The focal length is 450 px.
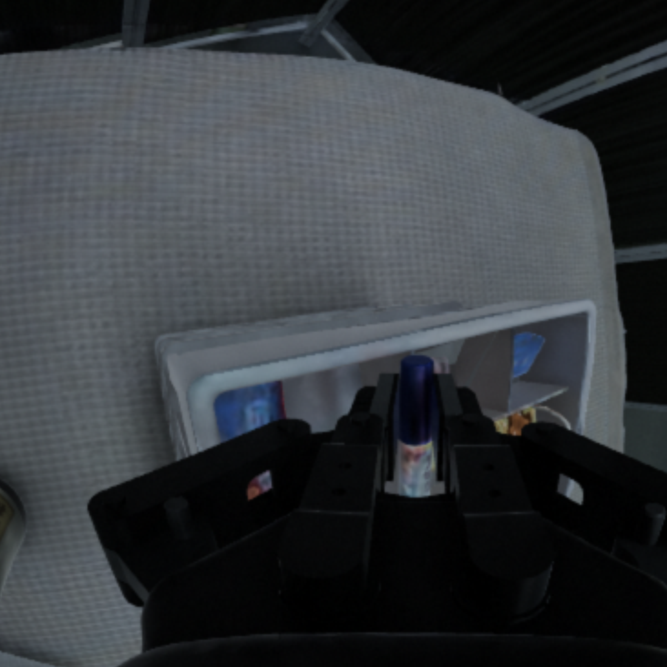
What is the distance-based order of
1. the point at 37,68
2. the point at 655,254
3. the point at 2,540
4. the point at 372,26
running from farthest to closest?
1. the point at 655,254
2. the point at 372,26
3. the point at 37,68
4. the point at 2,540

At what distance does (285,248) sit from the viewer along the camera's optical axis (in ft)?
1.315

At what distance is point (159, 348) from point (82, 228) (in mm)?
132

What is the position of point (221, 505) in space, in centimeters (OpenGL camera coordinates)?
(-2.5, -3.7, -9.1)

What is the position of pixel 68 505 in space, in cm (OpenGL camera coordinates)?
(-23.0, -14.8, -32.1)

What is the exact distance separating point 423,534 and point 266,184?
369 millimetres

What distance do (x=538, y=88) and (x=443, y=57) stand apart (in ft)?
0.830

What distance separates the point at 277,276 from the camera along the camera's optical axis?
39.9cm

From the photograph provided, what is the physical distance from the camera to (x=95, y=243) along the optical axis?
0.330m

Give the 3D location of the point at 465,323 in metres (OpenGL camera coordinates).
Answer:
(0.054, 0.004, -0.179)

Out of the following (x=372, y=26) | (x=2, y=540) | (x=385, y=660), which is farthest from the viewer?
(x=372, y=26)

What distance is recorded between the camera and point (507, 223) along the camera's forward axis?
1.709 feet

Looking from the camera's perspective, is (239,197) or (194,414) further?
(239,197)

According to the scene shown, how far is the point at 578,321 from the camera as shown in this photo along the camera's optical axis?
224 mm

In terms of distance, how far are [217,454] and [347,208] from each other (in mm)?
361

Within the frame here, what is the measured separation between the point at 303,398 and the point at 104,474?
23.9cm

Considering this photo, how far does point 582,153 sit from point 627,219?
591 millimetres

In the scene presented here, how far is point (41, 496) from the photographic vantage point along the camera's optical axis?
1.019ft

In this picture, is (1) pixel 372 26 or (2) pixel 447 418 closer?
(2) pixel 447 418

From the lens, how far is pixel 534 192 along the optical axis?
0.545m

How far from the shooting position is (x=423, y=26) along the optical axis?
88.3cm

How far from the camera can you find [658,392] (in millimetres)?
1218

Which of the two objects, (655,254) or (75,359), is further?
(655,254)
